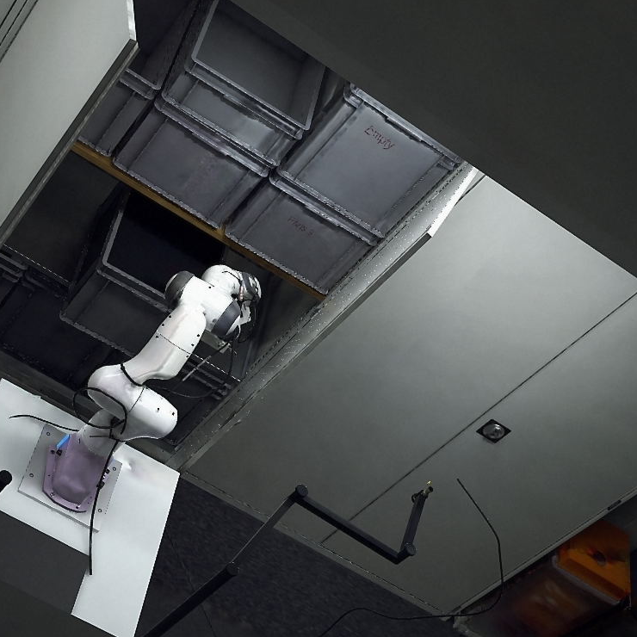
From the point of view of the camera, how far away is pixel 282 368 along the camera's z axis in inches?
142.44

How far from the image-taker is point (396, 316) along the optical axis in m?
4.184

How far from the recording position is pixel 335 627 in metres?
4.911

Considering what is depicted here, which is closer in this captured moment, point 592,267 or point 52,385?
point 592,267

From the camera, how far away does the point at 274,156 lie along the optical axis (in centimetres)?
388.8

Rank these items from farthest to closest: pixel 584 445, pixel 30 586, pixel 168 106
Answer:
1. pixel 584 445
2. pixel 168 106
3. pixel 30 586

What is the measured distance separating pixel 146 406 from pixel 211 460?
1.416 m

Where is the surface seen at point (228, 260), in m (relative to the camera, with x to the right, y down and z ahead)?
(-0.337, -0.217, 4.887)

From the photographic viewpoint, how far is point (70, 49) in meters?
3.253

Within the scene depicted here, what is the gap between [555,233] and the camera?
3867 millimetres

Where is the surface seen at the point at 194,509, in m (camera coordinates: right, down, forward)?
(-0.461, 0.707, 4.843)

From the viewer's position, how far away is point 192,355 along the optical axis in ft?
14.768

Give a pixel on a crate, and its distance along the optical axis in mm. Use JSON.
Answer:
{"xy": [288, 218], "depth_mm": 4032}

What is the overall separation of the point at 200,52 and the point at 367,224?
2.431ft

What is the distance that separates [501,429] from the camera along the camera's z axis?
445.0 cm

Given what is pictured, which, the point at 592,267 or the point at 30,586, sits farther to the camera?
the point at 592,267

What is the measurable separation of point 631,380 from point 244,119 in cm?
151.5

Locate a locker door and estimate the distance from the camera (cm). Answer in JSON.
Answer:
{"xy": [238, 409], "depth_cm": 388.6}

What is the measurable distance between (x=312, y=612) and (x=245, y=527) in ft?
1.322
